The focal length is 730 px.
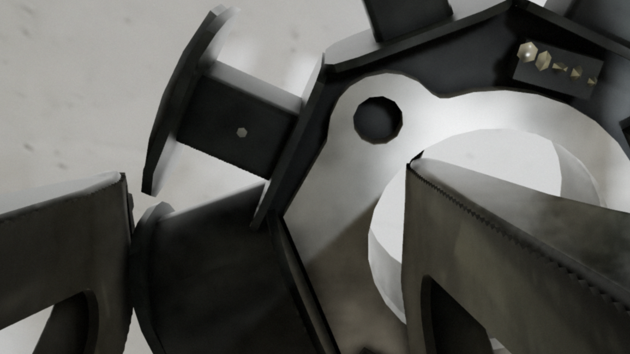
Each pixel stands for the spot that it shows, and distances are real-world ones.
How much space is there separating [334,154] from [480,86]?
0.061 feet

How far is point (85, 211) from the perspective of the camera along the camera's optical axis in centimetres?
7.4

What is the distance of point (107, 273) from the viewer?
0.270ft

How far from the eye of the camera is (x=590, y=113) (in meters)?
0.09

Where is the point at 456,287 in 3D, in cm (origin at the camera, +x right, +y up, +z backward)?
(1.2, -0.9, -6.2)

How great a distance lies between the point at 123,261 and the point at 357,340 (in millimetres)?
31

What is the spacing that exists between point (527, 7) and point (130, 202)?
0.05m

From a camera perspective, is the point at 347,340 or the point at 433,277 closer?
the point at 433,277

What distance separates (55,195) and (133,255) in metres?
0.02

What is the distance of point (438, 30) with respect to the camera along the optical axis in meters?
0.08

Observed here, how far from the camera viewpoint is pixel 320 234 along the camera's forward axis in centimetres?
8.8

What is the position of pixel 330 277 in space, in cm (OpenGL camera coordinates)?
(0.2, -1.2, -9.0)

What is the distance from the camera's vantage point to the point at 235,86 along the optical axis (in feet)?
0.28

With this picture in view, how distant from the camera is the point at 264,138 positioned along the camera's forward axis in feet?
0.28

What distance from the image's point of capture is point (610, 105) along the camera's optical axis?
8.5cm

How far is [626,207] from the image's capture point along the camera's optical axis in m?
0.09

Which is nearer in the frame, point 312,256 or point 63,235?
point 63,235

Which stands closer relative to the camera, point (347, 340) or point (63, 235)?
point (63, 235)

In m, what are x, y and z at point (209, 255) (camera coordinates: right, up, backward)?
(-0.013, -0.009, -0.088)

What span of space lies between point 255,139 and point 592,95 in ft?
0.13
